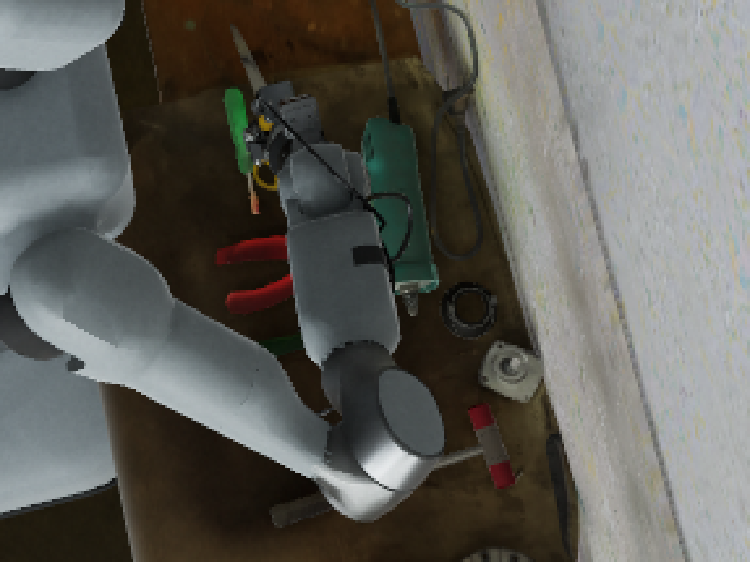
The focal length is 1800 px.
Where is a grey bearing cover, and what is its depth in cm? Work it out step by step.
Position in the image: (523, 369)
Opposite edges: (483, 356), (537, 383)
Size in pixels = sqrt((537 - 483)^2 + (383 - 356)^2) = 60 px
Physical size: about 7.2 cm
Distance = focal length * physical size / size in pixels = 1800 * 7.2 / 60 = 216.0 cm
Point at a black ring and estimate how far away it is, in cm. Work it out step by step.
Position in the image: (450, 301)
Opposite edges: (469, 282), (469, 339)
Size in pixels = 339 - 282 = 57 px
Physical size: about 6.8 cm
Distance = focal length * physical size / size in pixels = 1800 * 6.8 / 57 = 214.7 cm
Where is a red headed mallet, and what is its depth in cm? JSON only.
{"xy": [492, 456], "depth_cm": 211.9}
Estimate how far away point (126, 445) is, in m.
2.192
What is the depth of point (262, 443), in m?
1.627
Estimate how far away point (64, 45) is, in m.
1.387
